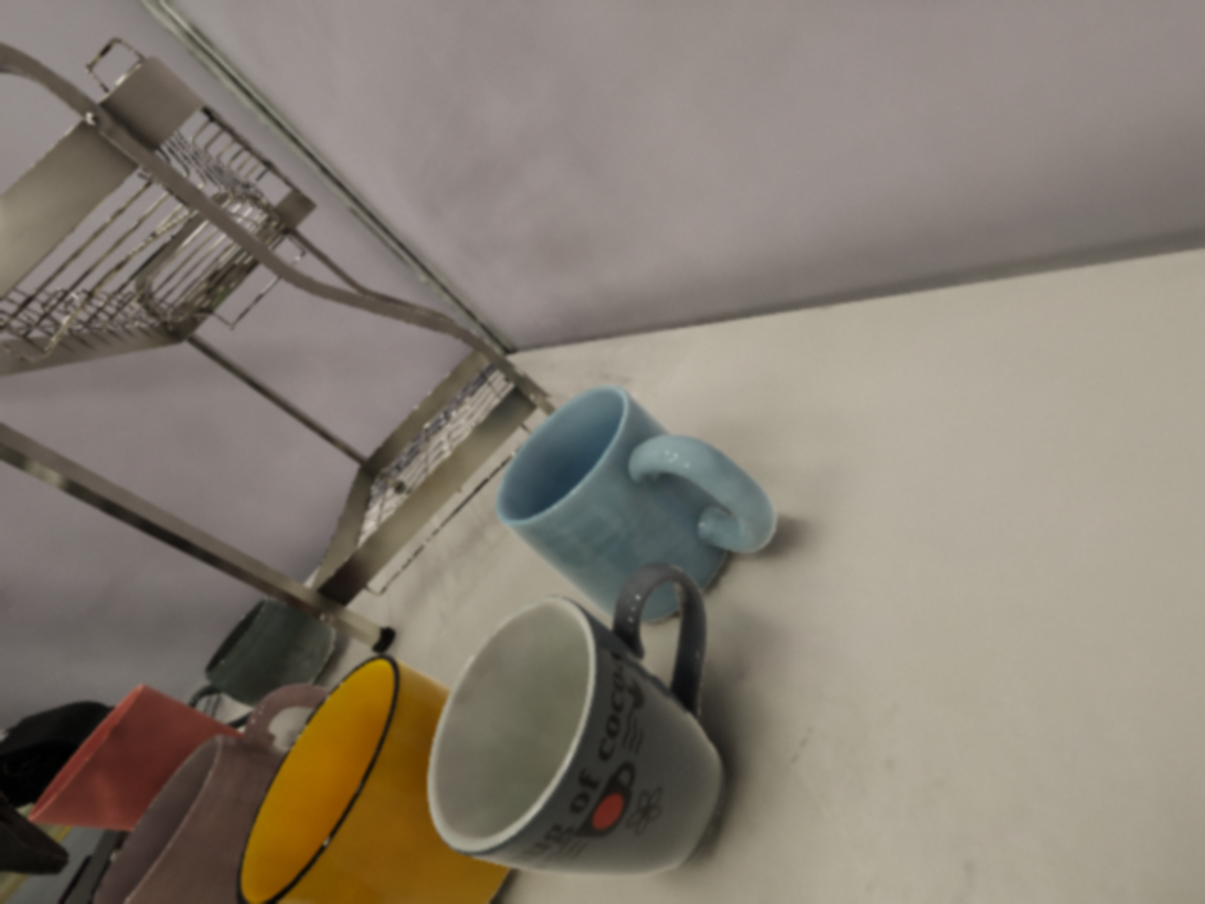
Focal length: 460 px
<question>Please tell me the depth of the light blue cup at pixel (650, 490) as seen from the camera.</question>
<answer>roughly 8.0 in</answer>
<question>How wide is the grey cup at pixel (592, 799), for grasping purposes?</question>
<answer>roughly 3.7 in</answer>
